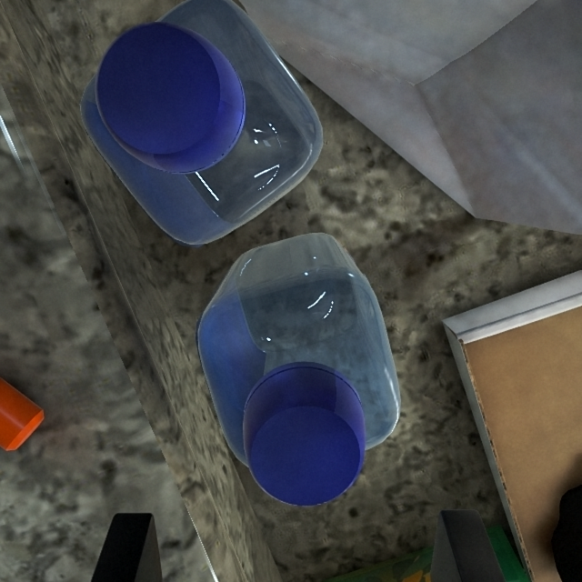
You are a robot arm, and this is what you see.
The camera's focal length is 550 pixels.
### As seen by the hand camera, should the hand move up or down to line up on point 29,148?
Up.

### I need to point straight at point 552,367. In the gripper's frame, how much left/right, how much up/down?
In the gripper's own frame, pointing the fingers straight at point 552,367 calls for a shift of 145 mm right and 77 mm down.

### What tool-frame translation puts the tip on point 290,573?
That's 1 mm left, 204 mm down and 152 mm forward.

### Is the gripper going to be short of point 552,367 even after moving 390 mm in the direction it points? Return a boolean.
false

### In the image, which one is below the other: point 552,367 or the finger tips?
In the image, the finger tips are below point 552,367.

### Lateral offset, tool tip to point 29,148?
Best guess: 87 mm left.

